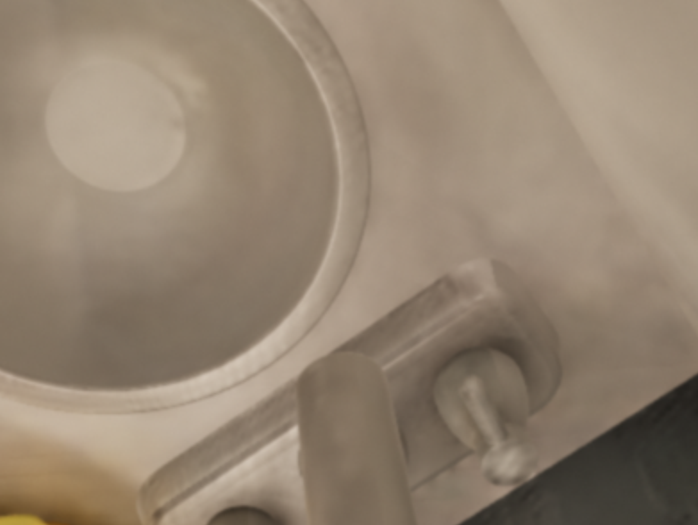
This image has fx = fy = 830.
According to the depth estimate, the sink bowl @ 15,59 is 28.2 cm from the camera.
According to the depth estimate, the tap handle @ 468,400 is 22.3 cm from the camera.
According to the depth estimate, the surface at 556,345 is 28.1 cm from the camera.
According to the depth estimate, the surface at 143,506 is 29.3 cm from the camera.
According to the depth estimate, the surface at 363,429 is 15.3 cm from the camera.
